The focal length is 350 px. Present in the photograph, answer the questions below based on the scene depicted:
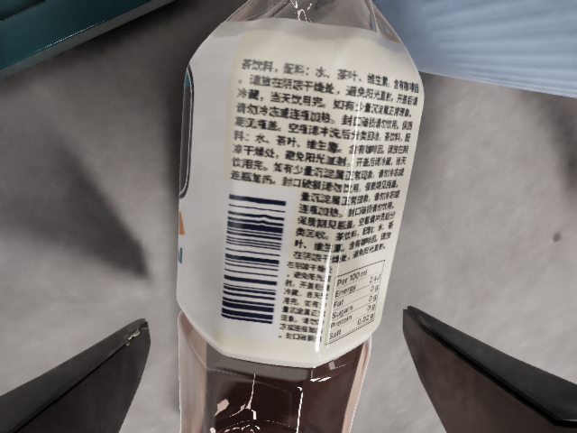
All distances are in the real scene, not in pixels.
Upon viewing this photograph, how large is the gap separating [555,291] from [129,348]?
0.213 m

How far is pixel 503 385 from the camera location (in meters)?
0.078

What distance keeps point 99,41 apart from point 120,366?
0.097m

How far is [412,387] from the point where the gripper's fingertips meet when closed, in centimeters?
11.2

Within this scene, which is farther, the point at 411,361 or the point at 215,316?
the point at 411,361

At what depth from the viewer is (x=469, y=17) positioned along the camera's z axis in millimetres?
74

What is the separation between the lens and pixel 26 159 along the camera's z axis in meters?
0.114

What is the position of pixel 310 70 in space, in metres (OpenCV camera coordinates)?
(0.004, -0.028, 0.068)

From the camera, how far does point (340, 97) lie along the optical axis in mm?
68

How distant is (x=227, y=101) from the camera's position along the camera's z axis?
0.236 feet

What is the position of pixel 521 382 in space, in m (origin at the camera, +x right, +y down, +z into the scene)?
(0.050, 0.036, 0.076)

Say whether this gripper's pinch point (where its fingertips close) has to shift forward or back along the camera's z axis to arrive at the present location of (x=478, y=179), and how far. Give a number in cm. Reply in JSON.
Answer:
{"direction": "forward", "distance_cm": 3.5}

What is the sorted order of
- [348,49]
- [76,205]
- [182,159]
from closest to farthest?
[348,49]
[182,159]
[76,205]

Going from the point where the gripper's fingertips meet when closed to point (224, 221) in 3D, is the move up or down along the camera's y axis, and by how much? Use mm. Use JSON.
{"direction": "up", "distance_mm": 40}

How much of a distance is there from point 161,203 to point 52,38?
0.057 m

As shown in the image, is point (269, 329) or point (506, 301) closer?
point (269, 329)

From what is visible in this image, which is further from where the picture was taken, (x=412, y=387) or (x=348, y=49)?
(x=412, y=387)

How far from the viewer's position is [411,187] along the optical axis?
0.150m

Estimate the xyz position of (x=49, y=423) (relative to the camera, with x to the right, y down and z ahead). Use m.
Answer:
(-0.051, 0.044, 0.075)

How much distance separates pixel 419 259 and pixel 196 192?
0.117 m

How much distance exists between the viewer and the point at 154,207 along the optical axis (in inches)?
5.04

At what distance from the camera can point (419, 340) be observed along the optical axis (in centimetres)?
11.0

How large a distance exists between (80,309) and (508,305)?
204 millimetres

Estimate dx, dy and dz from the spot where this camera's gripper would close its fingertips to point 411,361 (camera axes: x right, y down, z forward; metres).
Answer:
(0.066, 0.036, 0.064)

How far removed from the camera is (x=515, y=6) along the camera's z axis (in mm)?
62

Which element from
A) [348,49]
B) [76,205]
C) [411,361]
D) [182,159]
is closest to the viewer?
[348,49]
